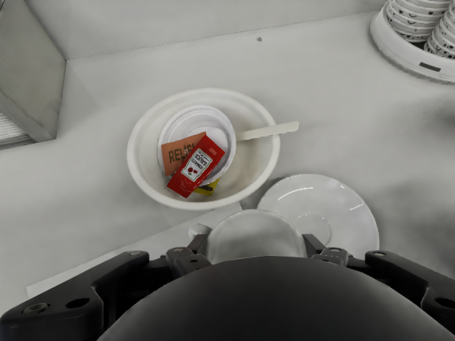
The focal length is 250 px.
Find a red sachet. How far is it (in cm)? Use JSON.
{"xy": [207, 154], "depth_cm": 26.7}
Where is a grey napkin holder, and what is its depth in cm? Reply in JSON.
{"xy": [29, 62], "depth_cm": 30.2}
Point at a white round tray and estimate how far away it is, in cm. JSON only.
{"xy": [415, 56], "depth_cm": 37.4}
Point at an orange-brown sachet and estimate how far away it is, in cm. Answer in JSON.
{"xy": [174, 149], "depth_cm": 27.8}
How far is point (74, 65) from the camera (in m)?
0.394
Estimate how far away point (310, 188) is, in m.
0.275
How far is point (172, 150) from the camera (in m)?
0.277
